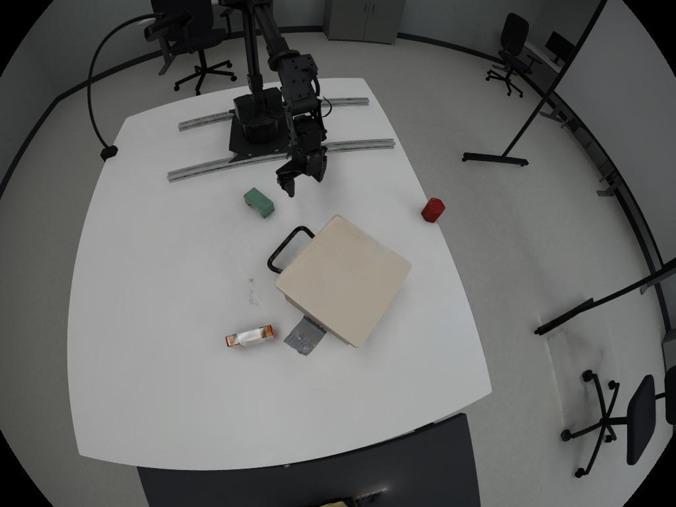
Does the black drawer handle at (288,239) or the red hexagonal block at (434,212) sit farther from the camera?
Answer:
The red hexagonal block.
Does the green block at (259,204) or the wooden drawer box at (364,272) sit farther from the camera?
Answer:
The green block.
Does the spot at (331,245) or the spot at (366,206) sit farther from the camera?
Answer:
The spot at (366,206).
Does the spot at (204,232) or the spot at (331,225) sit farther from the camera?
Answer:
The spot at (204,232).
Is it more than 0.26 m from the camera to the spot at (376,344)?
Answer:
Yes.
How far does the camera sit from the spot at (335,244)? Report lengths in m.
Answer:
About 0.391 m.
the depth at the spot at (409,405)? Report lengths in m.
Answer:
About 0.393 m.
